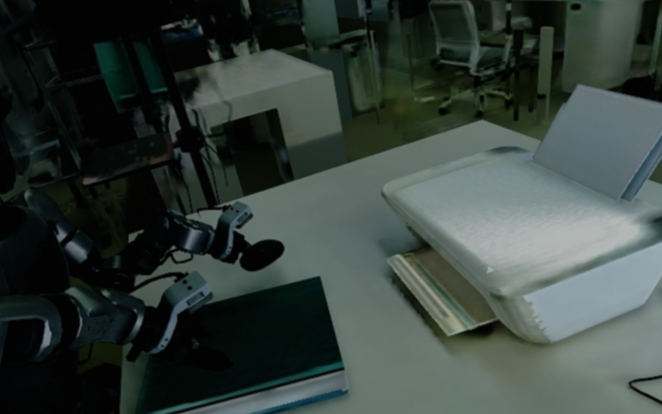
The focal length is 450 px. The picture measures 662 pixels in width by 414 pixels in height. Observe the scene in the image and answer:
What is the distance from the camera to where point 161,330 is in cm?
58.1

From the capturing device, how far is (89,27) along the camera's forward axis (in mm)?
1358

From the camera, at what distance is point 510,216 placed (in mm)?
777

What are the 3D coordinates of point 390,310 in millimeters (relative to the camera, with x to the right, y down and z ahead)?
(111, 194, 846)

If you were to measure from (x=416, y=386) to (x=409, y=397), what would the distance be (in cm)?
2.2

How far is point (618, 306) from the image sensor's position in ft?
2.335

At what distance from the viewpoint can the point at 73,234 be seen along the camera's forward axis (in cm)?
79.8

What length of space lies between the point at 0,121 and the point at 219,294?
20.55 inches

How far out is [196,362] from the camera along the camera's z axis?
59.3cm

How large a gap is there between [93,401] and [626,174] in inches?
39.36

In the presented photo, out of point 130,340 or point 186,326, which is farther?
point 186,326

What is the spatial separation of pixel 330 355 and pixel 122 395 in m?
0.370

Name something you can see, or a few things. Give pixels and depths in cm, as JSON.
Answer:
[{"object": "white printer", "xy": [497, 231], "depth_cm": 74.5}, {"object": "stand", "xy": [97, 2], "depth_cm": 127.3}]

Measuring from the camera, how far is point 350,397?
0.693m

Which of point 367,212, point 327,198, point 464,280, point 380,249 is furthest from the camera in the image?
point 327,198

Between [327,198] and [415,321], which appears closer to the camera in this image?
[415,321]

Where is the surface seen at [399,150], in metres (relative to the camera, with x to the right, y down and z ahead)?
(0.226, -0.188, 1.505)

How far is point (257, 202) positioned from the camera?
1.345 meters
